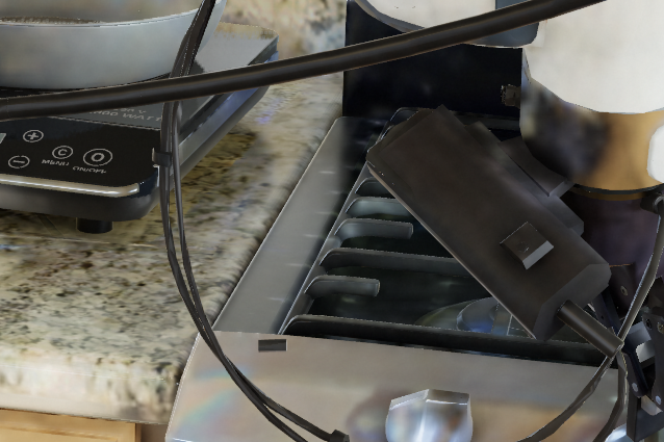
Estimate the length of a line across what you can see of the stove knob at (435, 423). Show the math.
Physical size ≈ 4.6 cm
Edges: (386, 423), (472, 423)
Size in pixels = 472 - 386 = 86 px
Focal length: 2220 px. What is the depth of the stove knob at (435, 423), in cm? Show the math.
Distance from the camera = focal length · physical size / size in pixels = 2220 · 4.6 / 86 = 118.7 cm
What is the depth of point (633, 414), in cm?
111.6
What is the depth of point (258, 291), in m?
1.347
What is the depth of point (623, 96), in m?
0.970
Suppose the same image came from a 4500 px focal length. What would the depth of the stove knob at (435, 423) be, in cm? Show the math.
Distance from the camera = focal length · physical size / size in pixels = 4500 · 4.6 / 86 = 240.7 cm
